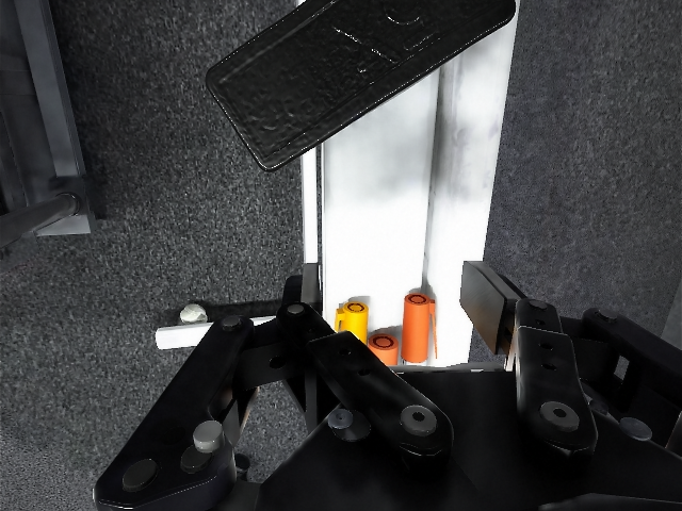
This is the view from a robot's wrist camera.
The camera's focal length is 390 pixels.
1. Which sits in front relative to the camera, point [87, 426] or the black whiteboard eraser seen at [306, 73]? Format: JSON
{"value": "black whiteboard eraser seen at [306, 73]"}
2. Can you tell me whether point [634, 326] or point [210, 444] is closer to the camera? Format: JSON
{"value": "point [210, 444]"}
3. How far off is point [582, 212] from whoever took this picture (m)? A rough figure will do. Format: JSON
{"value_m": 1.21}
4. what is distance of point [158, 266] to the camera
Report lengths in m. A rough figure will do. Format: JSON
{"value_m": 0.98}
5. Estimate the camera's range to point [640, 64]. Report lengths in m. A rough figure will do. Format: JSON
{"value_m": 1.08}
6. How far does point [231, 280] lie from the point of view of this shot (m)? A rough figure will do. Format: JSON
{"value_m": 1.04}
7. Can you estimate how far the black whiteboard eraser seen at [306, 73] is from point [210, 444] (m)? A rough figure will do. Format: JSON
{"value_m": 0.14}
